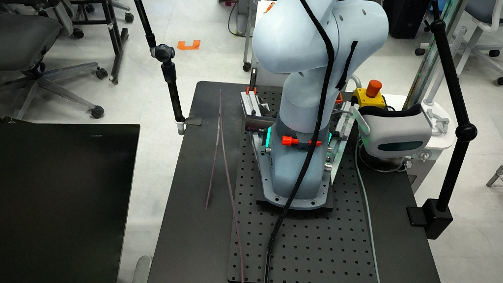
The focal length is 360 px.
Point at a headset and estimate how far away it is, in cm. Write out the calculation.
Location: (387, 130)
Edge pixels: (392, 111), (394, 157)
Size in the image = √((394 - 392)² + (157 - 111)²) = 46 px
Actual size ≈ 11.7 cm
Distance = focal length × actual size / size in the image = 360 × 11.7 / 46 = 91.6 cm
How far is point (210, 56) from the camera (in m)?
2.49
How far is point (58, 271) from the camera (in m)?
0.73
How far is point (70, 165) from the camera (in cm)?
91.9
